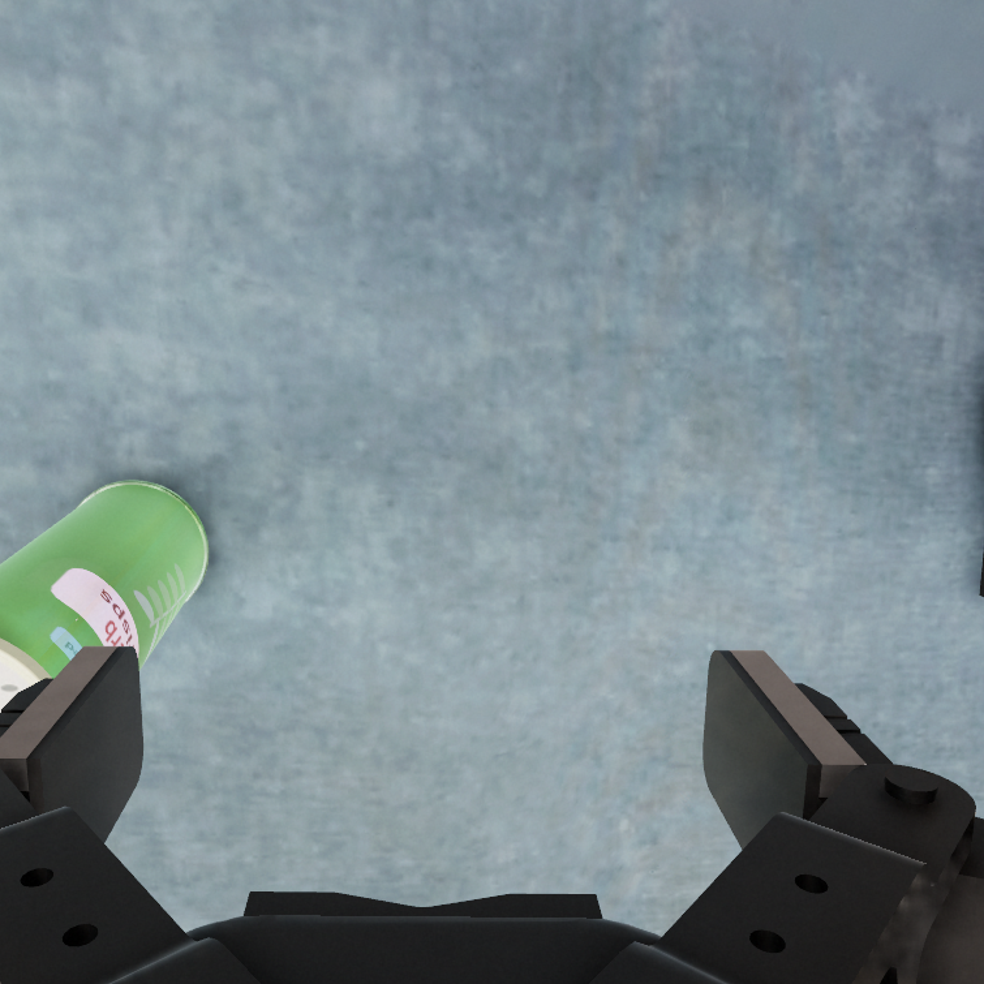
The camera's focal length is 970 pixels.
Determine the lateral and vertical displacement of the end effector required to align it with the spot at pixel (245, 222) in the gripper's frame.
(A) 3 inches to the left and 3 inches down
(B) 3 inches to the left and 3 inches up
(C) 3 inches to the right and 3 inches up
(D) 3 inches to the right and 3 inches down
(B) 3 inches to the left and 3 inches up
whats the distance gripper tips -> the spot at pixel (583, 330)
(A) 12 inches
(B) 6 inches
(A) 12 inches
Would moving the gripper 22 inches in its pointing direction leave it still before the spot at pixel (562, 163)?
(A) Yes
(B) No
(B) No
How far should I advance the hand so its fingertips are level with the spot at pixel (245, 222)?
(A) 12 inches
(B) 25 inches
(A) 12 inches
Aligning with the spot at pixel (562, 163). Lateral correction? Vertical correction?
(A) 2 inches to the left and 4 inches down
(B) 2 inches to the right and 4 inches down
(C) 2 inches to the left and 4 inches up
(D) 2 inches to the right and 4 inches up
(D) 2 inches to the right and 4 inches up
